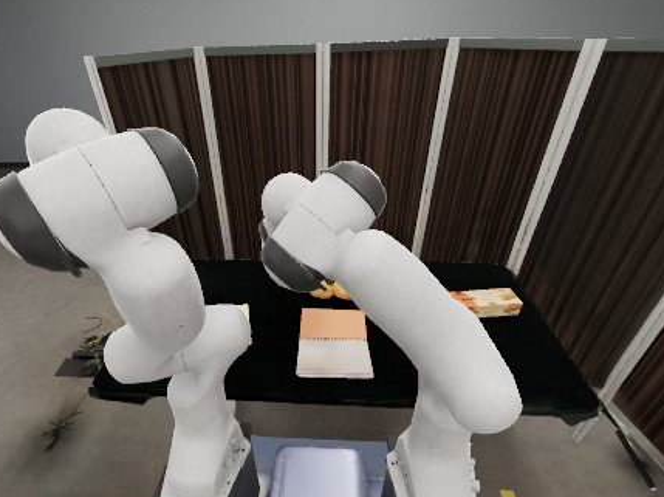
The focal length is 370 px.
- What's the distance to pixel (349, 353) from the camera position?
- The estimated depth of pixel (349, 353) from the camera is 42.5 inches.
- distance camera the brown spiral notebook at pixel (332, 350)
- Seen from the camera, the brown spiral notebook at pixel (332, 350) lies at a depth of 42.9 inches.
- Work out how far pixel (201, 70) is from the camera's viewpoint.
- The distance between the lens and pixel (201, 70) is 60.8 inches.
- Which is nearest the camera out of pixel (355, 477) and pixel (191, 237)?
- Between pixel (355, 477) and pixel (191, 237), the one closer to the camera is pixel (355, 477).
